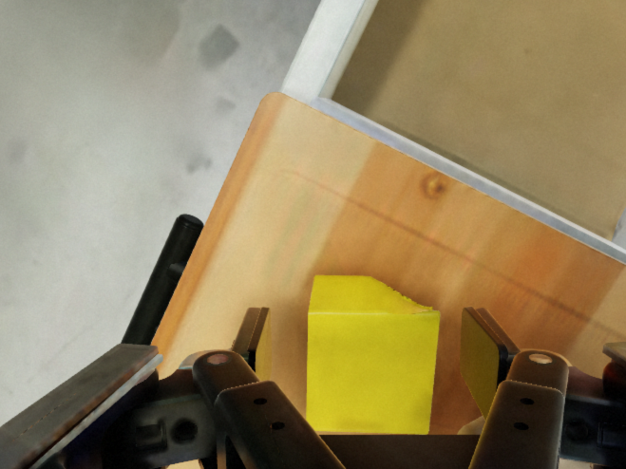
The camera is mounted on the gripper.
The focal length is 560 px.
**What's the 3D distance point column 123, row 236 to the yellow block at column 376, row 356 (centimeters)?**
~69.8 cm.

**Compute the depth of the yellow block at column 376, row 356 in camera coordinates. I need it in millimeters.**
~172 mm.

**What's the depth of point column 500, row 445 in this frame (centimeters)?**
~8.7 cm.

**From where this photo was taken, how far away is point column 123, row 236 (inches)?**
~31.8 in.

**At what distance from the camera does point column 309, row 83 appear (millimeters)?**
~187 mm.

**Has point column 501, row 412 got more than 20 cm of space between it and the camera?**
No.

